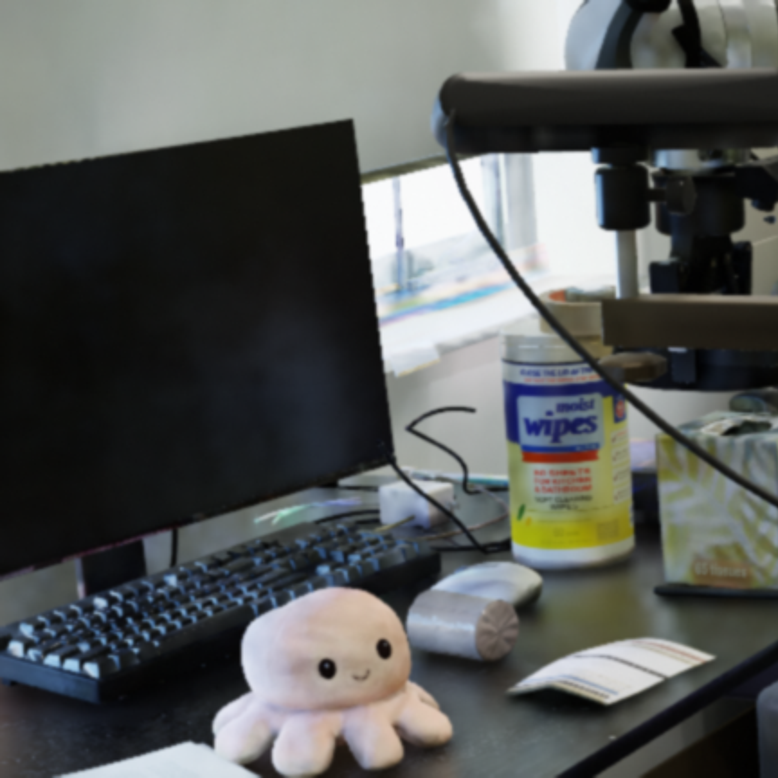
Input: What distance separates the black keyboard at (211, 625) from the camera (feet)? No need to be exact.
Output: 8ft.
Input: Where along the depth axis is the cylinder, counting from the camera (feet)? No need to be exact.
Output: 8ft.
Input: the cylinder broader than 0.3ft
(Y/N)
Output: N.
